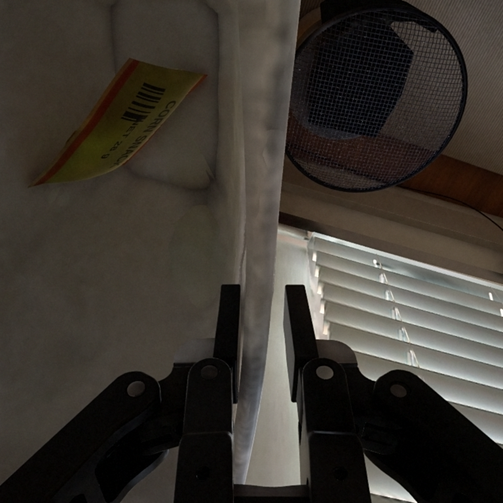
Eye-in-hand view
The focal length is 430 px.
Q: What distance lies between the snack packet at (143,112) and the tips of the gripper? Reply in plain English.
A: Right now, the snack packet at (143,112) is 20.6 centimetres from the gripper tips.
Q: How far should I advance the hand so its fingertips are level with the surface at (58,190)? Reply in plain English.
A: Along the tool axis, the surface at (58,190) sits beyond the tool tip by 18.9 centimetres.
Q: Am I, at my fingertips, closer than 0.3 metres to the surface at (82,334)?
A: yes
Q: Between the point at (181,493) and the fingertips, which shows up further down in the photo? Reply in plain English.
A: The point at (181,493) is further down in the photo.
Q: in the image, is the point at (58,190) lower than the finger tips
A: No.
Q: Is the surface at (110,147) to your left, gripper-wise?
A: yes
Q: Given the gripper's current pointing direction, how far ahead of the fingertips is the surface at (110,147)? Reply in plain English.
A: Along the gripper's pointing direction, the surface at (110,147) lies ahead of the fingertips by 18.7 centimetres.
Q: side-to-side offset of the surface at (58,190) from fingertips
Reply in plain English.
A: Seen from the wrist camera, the surface at (58,190) is offset from the fingertips by 15.8 centimetres to the left.
